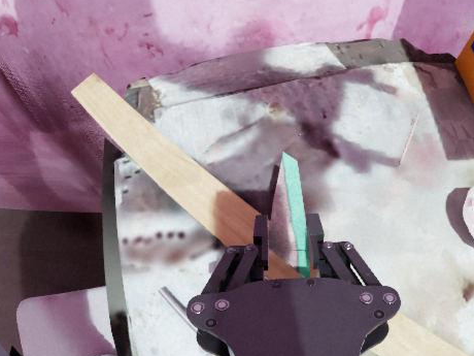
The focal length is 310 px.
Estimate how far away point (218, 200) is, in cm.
24.4
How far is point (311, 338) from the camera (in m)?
0.096
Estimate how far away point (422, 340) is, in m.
0.177
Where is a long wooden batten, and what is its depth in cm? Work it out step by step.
Pixel: (145, 149)
Edges: (151, 179), (178, 147)
Span in pixels = √((178 − 151)² + (179 − 147)²) = 42 px
Physical span ≈ 3.8 cm
Distance from the camera = focal length × physical span / span in pixels = 310 × 3.8 / 42 = 28.0 cm
